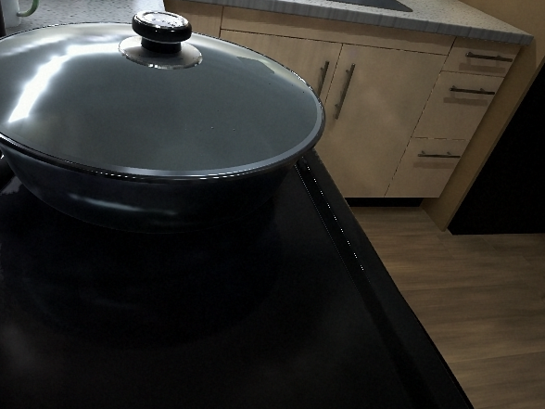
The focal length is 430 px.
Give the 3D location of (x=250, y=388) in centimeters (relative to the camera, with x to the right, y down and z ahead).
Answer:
(-1.2, 10.1, 23.7)

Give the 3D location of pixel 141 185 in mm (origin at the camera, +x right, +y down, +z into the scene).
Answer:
(-74, -10, 239)

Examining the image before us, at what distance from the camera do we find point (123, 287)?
0.271 metres

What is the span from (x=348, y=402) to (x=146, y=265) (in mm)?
152

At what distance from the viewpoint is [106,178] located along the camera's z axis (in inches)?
9.20

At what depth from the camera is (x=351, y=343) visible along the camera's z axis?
0.275m

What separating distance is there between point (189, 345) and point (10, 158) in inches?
6.33

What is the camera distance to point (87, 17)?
81.1 centimetres

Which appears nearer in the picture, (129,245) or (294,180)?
(129,245)

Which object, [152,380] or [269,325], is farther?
[269,325]

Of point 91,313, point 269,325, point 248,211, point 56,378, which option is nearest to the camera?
point 56,378

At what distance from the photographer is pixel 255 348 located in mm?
257

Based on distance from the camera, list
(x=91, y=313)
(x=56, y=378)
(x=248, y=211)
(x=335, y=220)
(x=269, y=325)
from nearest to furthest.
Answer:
(x=56, y=378)
(x=91, y=313)
(x=269, y=325)
(x=248, y=211)
(x=335, y=220)

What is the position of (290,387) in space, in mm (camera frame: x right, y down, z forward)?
(10, 102, 242)

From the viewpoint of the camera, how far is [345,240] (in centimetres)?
33.9

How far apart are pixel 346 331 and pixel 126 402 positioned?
0.139 m

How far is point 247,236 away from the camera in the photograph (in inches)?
13.14

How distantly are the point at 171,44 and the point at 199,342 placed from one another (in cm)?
20.6

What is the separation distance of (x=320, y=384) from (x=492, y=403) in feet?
4.504

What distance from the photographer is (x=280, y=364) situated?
0.252 m

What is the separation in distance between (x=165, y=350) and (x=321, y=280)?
122mm

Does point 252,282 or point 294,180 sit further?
point 294,180

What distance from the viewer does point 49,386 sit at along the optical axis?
0.214m
